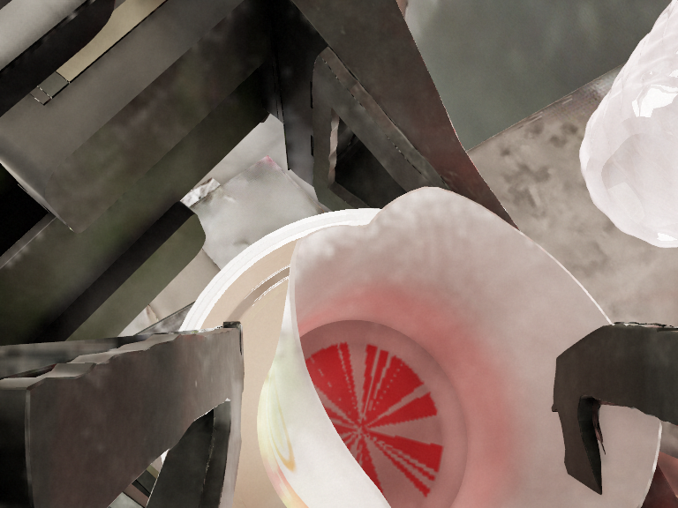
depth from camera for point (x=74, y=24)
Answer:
Approx. 7.8cm.
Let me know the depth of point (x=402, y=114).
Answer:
Approx. 11.8cm.
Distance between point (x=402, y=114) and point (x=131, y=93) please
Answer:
Approx. 4.6cm.
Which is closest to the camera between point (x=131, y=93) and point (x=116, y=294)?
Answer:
Point (x=131, y=93).
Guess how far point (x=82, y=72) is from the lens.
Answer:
Approx. 10.7cm.
